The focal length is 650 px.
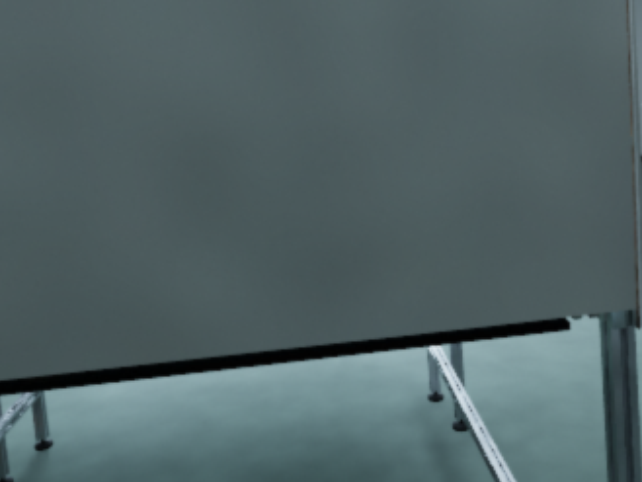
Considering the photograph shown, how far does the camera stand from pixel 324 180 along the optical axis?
2.263 feet

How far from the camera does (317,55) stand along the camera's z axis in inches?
25.93

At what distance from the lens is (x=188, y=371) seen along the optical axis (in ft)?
2.557

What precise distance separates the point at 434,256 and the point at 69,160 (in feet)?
1.288

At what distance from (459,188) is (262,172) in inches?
8.31

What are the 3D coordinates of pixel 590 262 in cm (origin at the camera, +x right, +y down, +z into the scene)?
(30.2, 2.1, 72.2)

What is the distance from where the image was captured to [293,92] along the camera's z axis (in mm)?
667

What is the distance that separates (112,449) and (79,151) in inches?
63.29

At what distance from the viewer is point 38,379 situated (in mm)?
785

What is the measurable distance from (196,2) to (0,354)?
416mm

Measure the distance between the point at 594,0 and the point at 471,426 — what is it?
3.799 feet

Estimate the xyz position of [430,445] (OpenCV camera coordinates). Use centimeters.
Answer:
(31.1, 55.1, 189.9)

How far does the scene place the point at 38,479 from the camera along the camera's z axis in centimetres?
197.5

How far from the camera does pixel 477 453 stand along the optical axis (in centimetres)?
183.5

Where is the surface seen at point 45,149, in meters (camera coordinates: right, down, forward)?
(-0.276, -0.097, 0.675)

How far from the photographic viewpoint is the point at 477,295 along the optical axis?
28.56 inches

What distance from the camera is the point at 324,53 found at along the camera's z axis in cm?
65.8

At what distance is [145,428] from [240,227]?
65.45 inches
